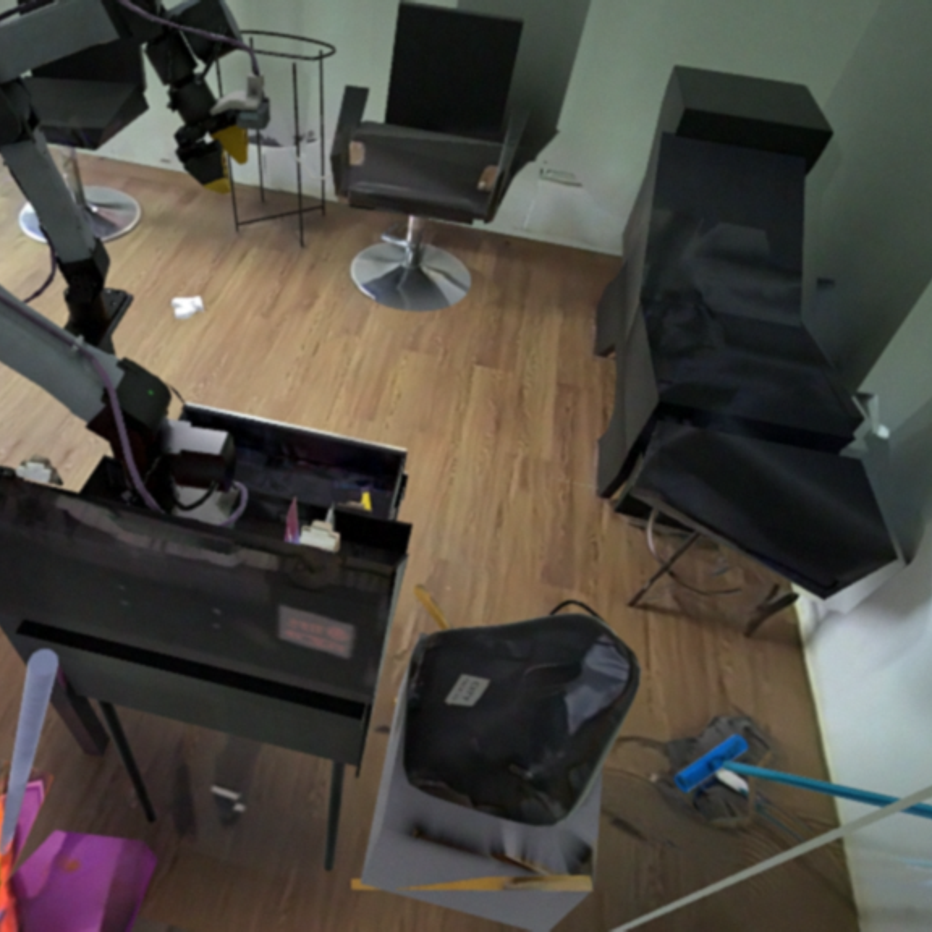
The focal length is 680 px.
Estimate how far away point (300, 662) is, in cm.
71.8
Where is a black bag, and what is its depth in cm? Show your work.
Position in the image: (541, 698)
Edges: (407, 669), (617, 733)
Size in pixels = sqrt((617 - 407)^2 + (733 - 669)^2) = 220 px
Actual size: about 35.7 cm
Depth = focal length * actual size / size in pixels = 680 * 35.7 / 220 = 110.3 cm
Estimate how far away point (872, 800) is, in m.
1.213
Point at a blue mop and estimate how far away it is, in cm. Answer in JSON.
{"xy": [725, 743], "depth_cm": 161.0}
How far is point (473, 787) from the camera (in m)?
1.019
